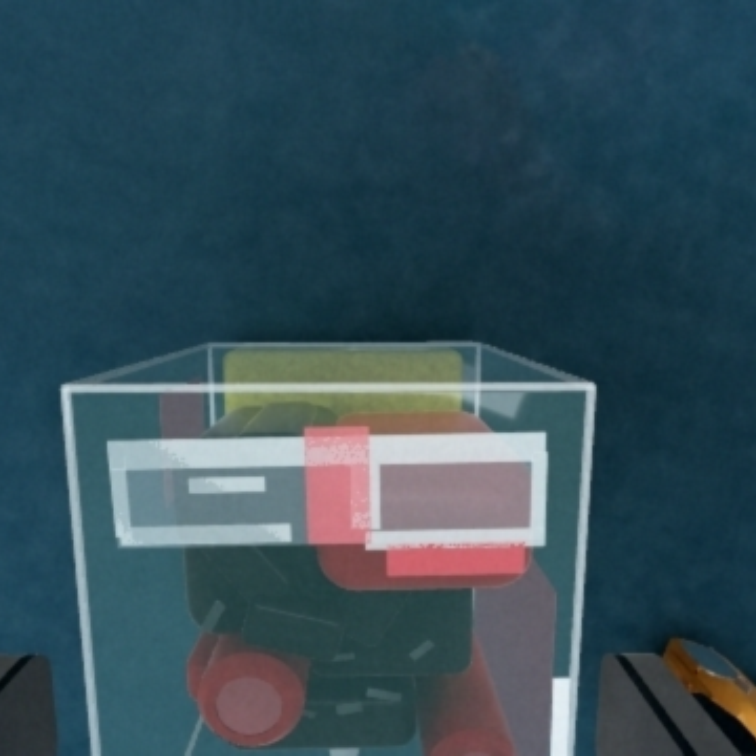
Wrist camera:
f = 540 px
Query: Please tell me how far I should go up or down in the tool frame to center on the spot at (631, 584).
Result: Down by 3.8 centimetres
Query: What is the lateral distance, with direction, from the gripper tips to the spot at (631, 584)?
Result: Right by 10.1 centimetres
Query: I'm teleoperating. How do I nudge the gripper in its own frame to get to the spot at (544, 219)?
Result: Right by 6.4 centimetres, then up by 8.7 centimetres, then forward by 9.7 centimetres
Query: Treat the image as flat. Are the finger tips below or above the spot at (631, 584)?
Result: Below
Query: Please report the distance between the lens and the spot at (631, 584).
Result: 19.0 centimetres
